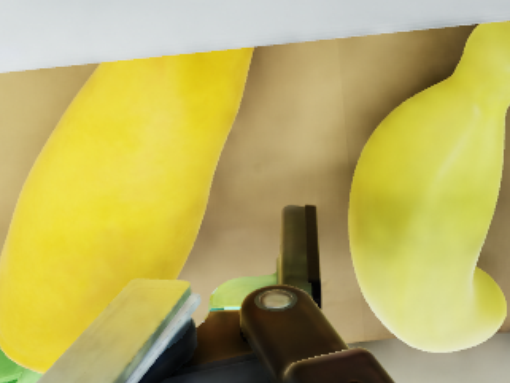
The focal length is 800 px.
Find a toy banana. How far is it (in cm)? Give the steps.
Pixel: (448, 208)
Endpoints: (357, 165), (498, 192)
Size in pixels = sqrt((498 - 357)**2 + (192 - 165)**2) = 144 px
True size ~ 3.0 cm
Depth = focal length * true size / size in pixels = 800 * 3.0 / 144 = 16.7 cm
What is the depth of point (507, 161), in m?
0.187
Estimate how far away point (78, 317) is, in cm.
15.7
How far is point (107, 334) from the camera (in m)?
0.110
